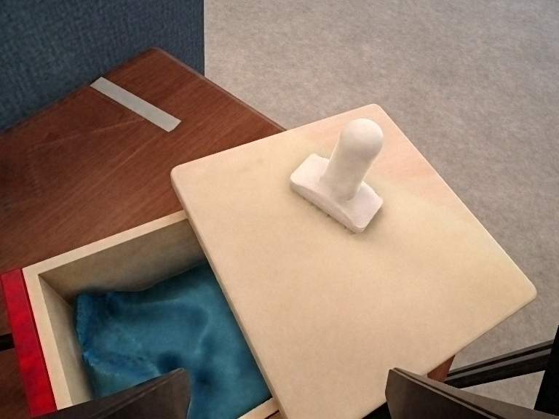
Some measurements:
the white utensil at pixel (332, 190) depth value: 19.4 cm
the spot at (238, 297) depth value: 17.4 cm
the spot at (303, 320) depth value: 17.3 cm
the spot at (319, 357) depth value: 16.6 cm
the spot at (439, 136) depth value: 137.1 cm
the spot at (490, 84) depth value: 158.0 cm
deeper object, the spot at (256, 160) vs the spot at (322, 281): the spot at (256, 160)
3D distance between the spot at (322, 281) and the white utensil at pixel (332, 190): 4.5 cm
